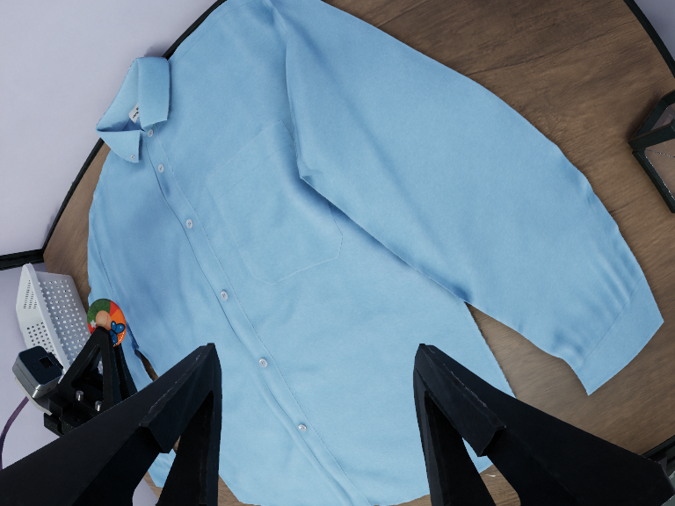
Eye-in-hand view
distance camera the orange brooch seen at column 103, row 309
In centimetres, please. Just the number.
22.3
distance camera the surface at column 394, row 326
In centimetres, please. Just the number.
28.1
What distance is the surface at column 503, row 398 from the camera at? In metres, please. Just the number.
0.057
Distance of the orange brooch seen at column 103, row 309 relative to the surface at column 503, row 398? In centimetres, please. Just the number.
28.9
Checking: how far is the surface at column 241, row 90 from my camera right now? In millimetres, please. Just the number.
303
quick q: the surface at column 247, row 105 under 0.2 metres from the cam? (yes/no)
No
